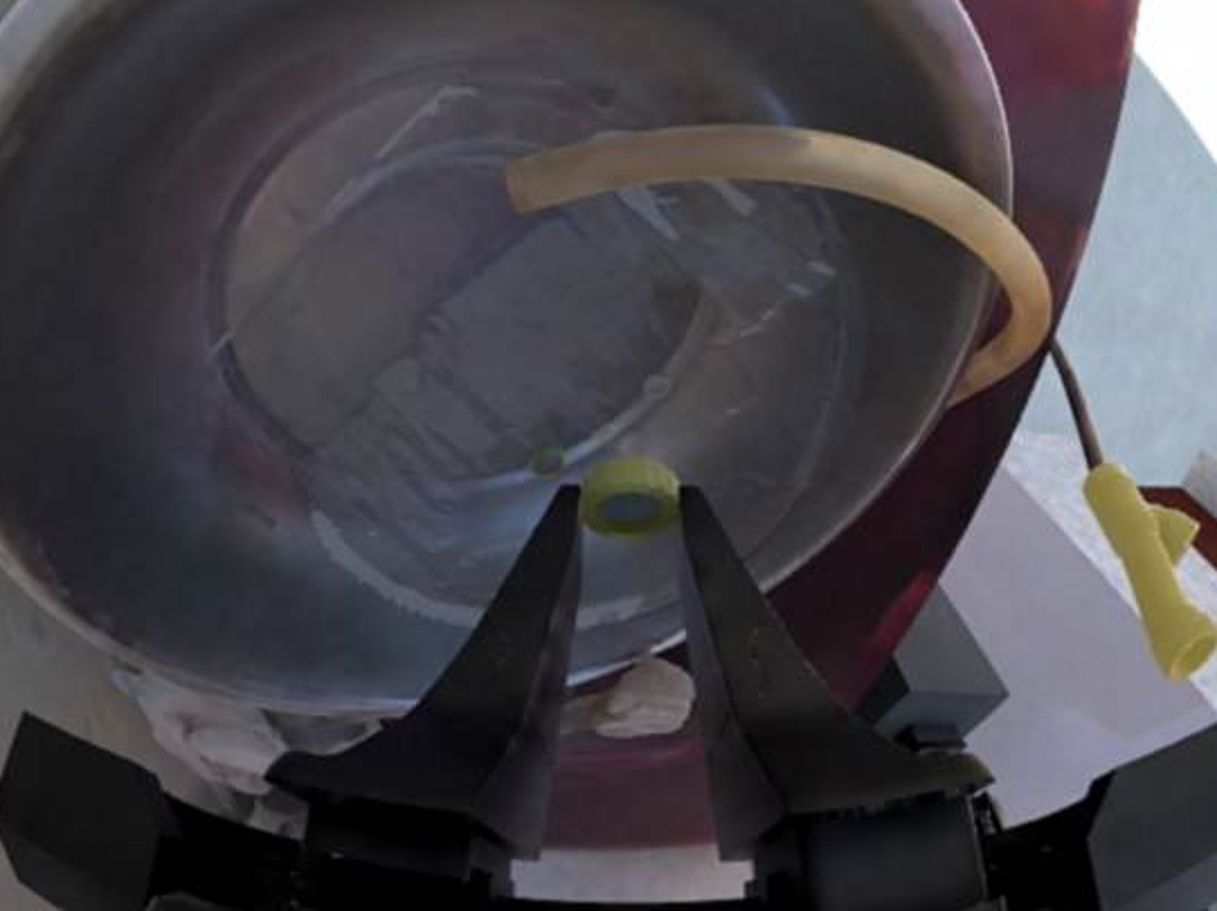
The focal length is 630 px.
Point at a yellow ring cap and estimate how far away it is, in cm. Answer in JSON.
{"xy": [606, 482], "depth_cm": 11.7}
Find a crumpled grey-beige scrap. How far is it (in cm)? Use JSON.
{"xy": [648, 698], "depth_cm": 30.1}
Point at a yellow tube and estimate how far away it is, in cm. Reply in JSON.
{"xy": [1177, 653], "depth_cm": 9.6}
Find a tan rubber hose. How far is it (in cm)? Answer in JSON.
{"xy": [761, 160], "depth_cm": 15.1}
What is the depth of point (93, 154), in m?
0.106
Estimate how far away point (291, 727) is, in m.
0.263
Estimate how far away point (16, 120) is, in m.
0.065
